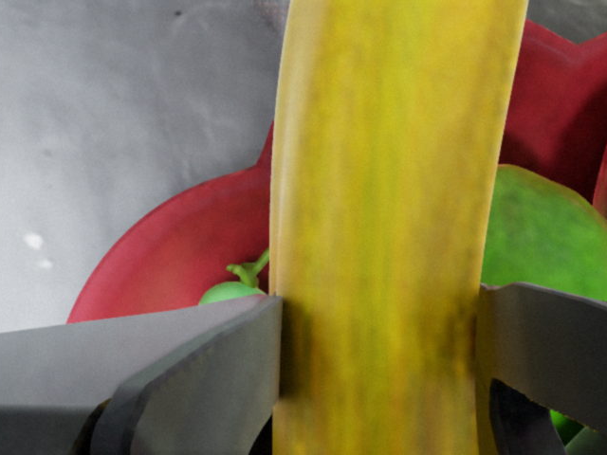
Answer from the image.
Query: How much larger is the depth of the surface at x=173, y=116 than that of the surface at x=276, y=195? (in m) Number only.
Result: 0.125
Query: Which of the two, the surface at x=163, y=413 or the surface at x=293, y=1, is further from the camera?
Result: surface at x=293, y=1
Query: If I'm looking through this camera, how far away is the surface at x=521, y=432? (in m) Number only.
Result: 0.081
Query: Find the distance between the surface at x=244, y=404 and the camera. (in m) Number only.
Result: 0.046
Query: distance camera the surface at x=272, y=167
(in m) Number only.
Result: 0.092
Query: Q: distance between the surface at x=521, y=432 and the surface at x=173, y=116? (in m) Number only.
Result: 0.158
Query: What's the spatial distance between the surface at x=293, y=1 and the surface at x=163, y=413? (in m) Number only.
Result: 0.077
